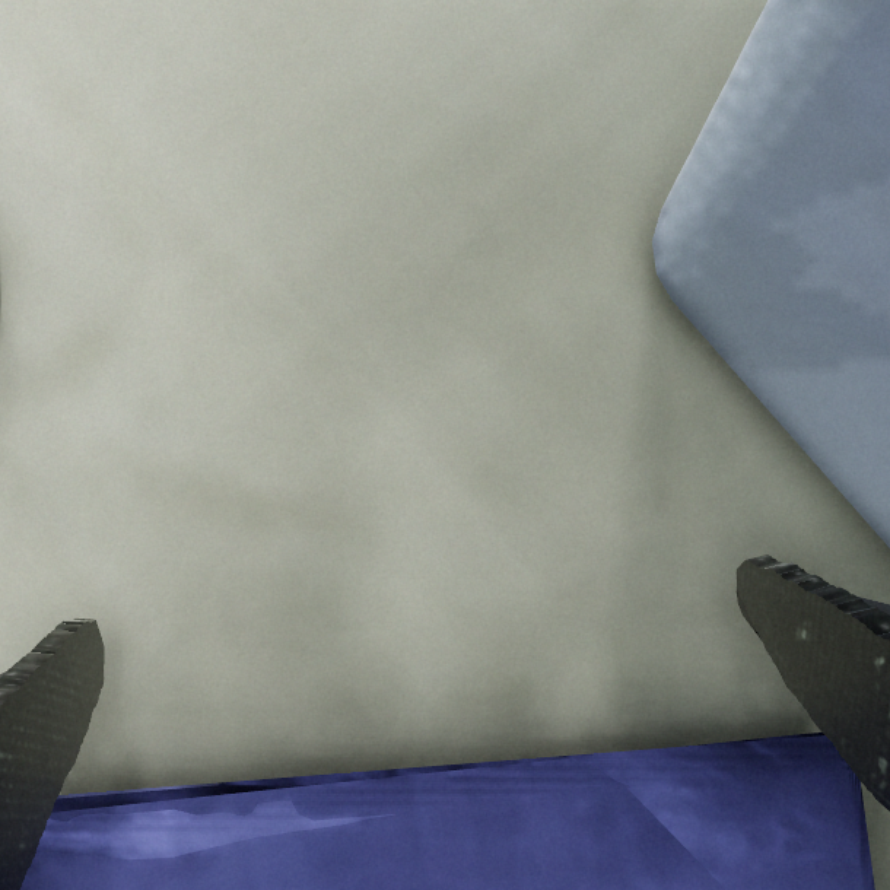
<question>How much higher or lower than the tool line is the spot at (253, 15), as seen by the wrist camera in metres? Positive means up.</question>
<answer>0.098</answer>
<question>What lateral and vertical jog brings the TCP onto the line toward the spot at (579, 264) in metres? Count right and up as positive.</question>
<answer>0.034, 0.053</answer>
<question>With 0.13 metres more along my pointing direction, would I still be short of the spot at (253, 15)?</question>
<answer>No</answer>
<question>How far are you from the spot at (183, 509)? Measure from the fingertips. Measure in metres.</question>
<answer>0.046</answer>
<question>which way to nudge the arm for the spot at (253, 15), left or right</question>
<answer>left</answer>
